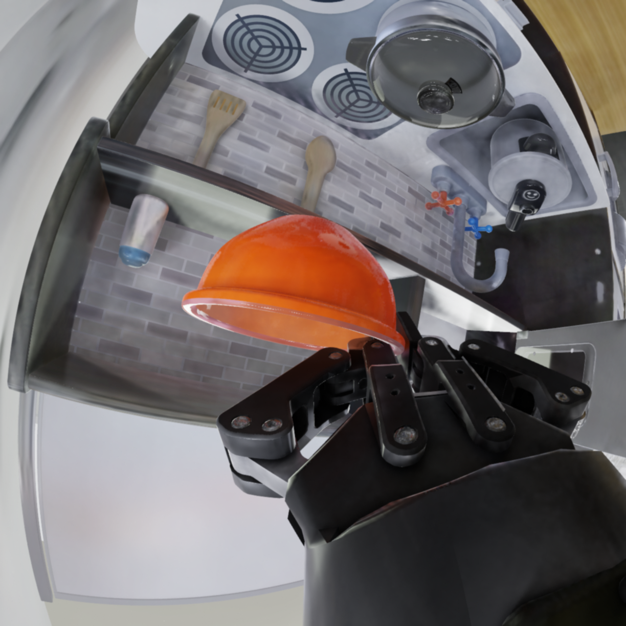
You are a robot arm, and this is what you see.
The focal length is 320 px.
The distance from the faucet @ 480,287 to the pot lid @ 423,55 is 32.1 centimetres.
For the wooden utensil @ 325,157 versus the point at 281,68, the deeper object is the wooden utensil @ 325,157.
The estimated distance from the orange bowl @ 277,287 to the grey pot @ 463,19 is 26.1 centimetres.
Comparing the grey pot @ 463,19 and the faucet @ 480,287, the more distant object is the faucet.
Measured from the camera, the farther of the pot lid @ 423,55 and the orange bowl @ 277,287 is the pot lid.
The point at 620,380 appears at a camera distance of 21.9 centimetres.
